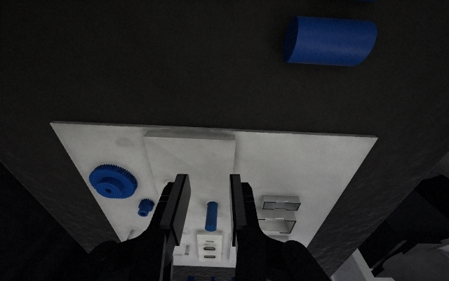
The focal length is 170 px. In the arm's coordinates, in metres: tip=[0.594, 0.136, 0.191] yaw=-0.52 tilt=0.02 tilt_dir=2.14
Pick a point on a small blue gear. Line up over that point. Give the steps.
Small blue gear: at (146, 203)
Spot straight below the gripper: (217, 122)
Offset right in the image ~ -0.113 m
Offset up in the image ~ -0.135 m
Image right, in the arm's axes = (cos(yaw), sin(yaw)) = (cos(-0.52), sin(-0.52)) = (0.868, -0.497)
Image up, in the arm's axes = (-sin(yaw), cos(yaw)) = (0.497, 0.868)
Move = offset right * image right + offset up * image up = -0.113 * (0.868, -0.497) + (-0.135) * (0.497, 0.868) = (-0.165, -0.061) m
Target = tip + move = (0.594, 0.136) + (-0.165, -0.061) = (0.429, 0.075) m
Length of the move = sqrt((-0.165)**2 + (-0.061)**2) = 0.176 m
Already lined up (within 0.02 m)? 0.176 >= 0.02, so no
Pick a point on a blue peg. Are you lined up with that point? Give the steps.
Blue peg: at (209, 220)
Spot straight below the gripper: (217, 122)
Offset right in the image ~ -0.011 m
Offset up in the image ~ -0.122 m
Image right, in the arm's axes = (cos(yaw), sin(yaw)) = (cos(-0.52), sin(-0.52)) = (0.868, -0.497)
Image up, in the arm's axes = (-sin(yaw), cos(yaw)) = (0.497, 0.868)
Move = offset right * image right + offset up * image up = -0.011 * (0.868, -0.497) + (-0.122) * (0.497, 0.868) = (-0.070, -0.100) m
Target = tip + move = (0.594, 0.136) + (-0.070, -0.100) = (0.524, 0.036) m
Length of the move = sqrt((-0.070)**2 + (-0.100)**2) = 0.122 m
Lined up (within 0.02 m)? 0.122 >= 0.02, so no
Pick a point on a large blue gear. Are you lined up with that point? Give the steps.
Large blue gear: at (113, 185)
Spot straight below the gripper: (217, 122)
Offset right in the image ~ -0.138 m
Offset up in the image ~ -0.083 m
Image right, in the arm's axes = (cos(yaw), sin(yaw)) = (cos(-0.52), sin(-0.52)) = (0.868, -0.497)
Image up, in the arm's axes = (-sin(yaw), cos(yaw)) = (0.497, 0.868)
Move = offset right * image right + offset up * image up = -0.138 * (0.868, -0.497) + (-0.083) * (0.497, 0.868) = (-0.161, -0.003) m
Target = tip + move = (0.594, 0.136) + (-0.161, -0.003) = (0.433, 0.133) m
Length of the move = sqrt((-0.161)**2 + (-0.003)**2) = 0.161 m
Lined up (within 0.02 m)? 0.161 >= 0.02, so no
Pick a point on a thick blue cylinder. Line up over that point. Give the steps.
Thick blue cylinder: at (347, 40)
Spot straight below the gripper: (217, 122)
Offset right in the image ~ 0.099 m
Offset up in the image ~ 0.083 m
Image right, in the arm's axes = (cos(yaw), sin(yaw)) = (cos(-0.52), sin(-0.52)) = (0.868, -0.497)
Image up, in the arm's axes = (-sin(yaw), cos(yaw)) = (0.497, 0.868)
Move = offset right * image right + offset up * image up = 0.099 * (0.868, -0.497) + 0.083 * (0.497, 0.868) = (0.127, 0.023) m
Target = tip + move = (0.594, 0.136) + (0.127, 0.023) = (0.721, 0.159) m
Length of the move = sqrt(0.127**2 + 0.023**2) = 0.129 m
Already lined up (within 0.02 m)? 0.129 >= 0.02, so no
